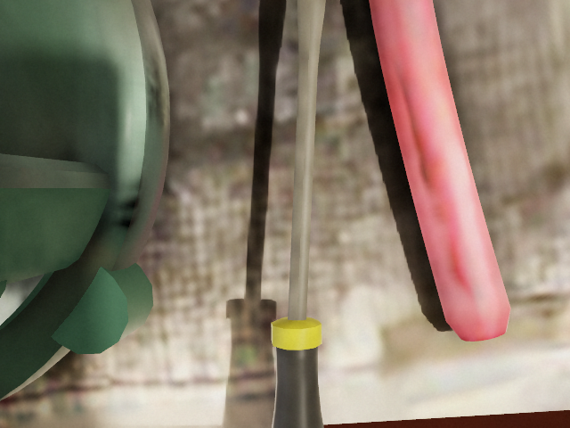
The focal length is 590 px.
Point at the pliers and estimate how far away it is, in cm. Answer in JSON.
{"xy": [412, 61], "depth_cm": 9.5}
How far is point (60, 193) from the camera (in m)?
0.08
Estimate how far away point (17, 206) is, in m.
0.07
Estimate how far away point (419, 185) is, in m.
0.10
